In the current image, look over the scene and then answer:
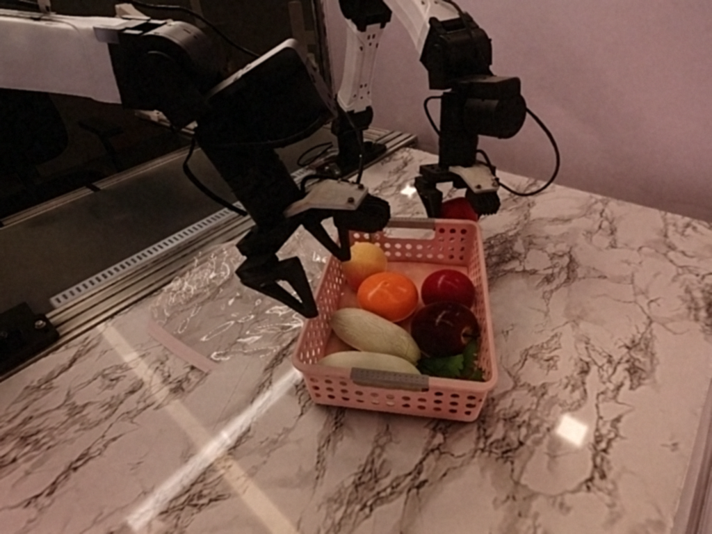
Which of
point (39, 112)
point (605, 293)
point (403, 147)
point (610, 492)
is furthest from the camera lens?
point (39, 112)

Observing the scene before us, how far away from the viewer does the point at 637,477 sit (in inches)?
15.36

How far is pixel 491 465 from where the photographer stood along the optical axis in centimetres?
41.0

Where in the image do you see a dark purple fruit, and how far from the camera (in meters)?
[456, 320], 0.465 meters

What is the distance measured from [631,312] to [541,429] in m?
0.240

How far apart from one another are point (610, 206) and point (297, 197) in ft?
2.124

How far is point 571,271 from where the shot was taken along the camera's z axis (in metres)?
0.627

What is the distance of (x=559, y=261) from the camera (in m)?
0.649

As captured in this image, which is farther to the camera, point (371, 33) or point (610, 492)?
point (371, 33)

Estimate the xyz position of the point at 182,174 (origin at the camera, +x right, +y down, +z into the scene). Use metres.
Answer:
(-0.445, -0.236, 1.037)

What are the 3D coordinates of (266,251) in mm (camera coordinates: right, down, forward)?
(-85, -15, 383)

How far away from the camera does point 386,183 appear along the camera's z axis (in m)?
0.905

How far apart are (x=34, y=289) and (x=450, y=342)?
71.6 cm

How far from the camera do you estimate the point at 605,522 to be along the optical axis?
363 mm

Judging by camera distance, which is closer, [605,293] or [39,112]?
[605,293]

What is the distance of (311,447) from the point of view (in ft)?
1.443

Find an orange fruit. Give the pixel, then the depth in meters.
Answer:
(391, 295), 0.532 meters

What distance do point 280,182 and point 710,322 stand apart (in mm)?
574

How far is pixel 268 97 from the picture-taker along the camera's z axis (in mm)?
338
